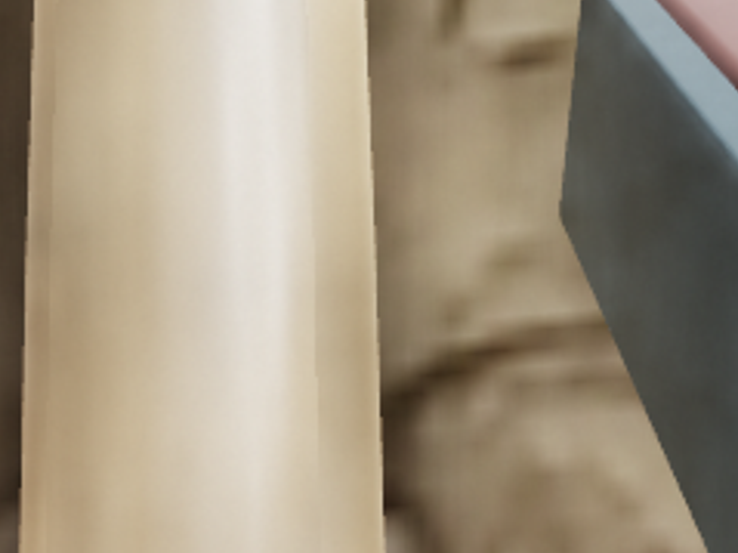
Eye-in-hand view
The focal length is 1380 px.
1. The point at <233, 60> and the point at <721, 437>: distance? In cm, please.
Approximately 5.0cm.
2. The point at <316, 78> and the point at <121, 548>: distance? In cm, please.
Approximately 3.8cm.
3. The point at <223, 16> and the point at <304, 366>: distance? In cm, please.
Approximately 2.7cm.
